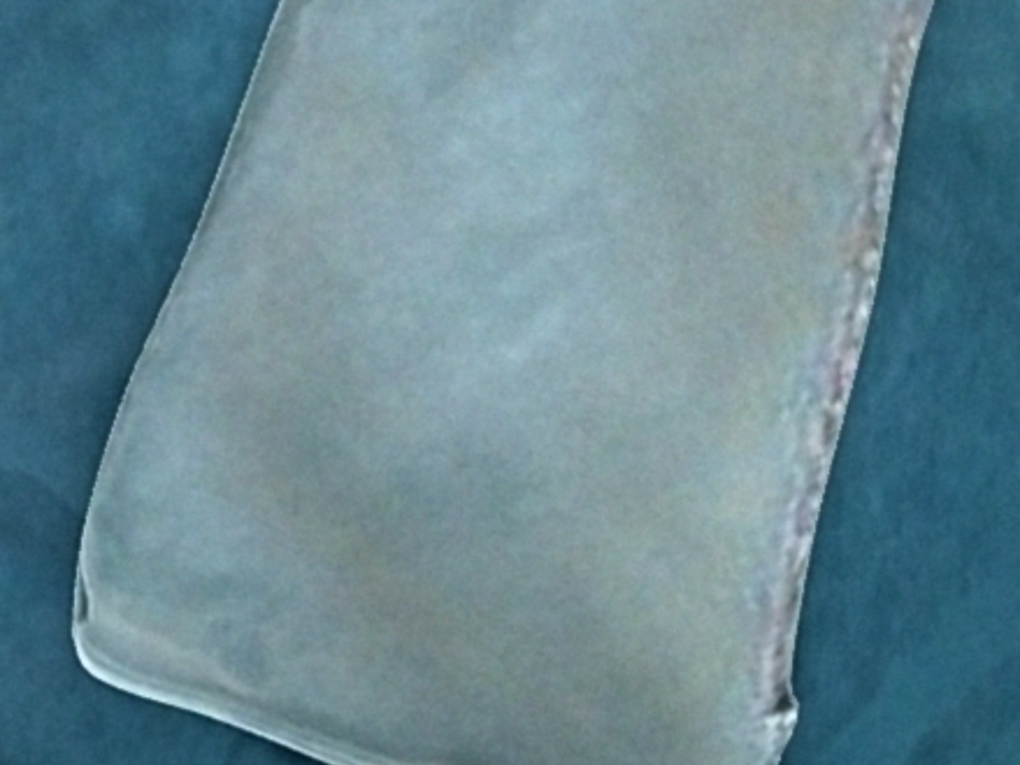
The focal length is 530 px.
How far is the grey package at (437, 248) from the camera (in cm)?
13.5
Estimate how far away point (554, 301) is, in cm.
12.7
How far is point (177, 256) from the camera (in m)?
0.15
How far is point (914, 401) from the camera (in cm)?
15.3
